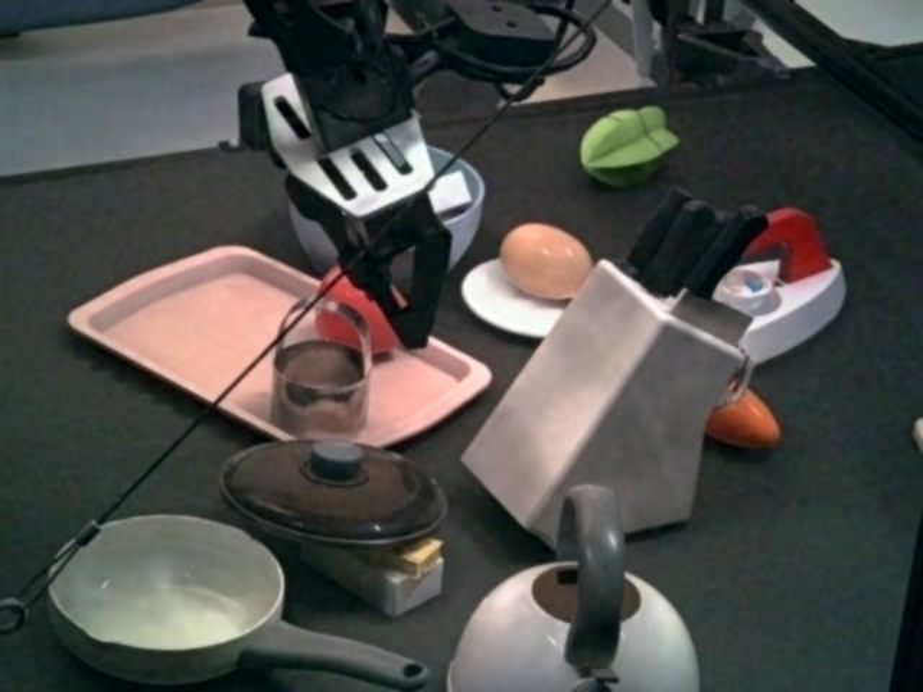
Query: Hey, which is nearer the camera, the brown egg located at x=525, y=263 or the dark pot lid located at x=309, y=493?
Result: dark pot lid
